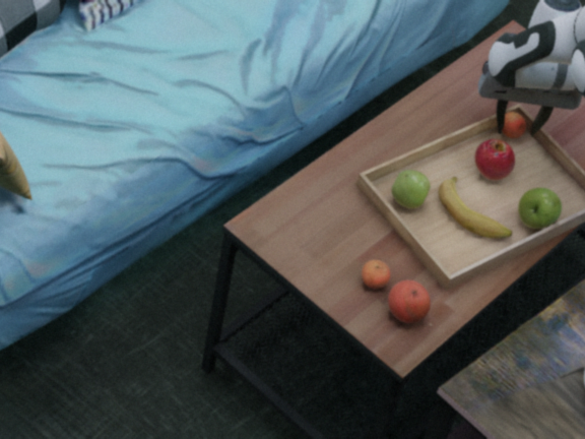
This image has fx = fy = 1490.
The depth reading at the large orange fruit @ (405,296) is 2.66 metres.
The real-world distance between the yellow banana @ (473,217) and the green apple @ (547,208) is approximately 0.14 metres.
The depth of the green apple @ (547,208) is 2.83 metres.
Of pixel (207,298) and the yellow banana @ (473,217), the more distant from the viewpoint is pixel (207,298).
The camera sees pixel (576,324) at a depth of 2.63 metres.
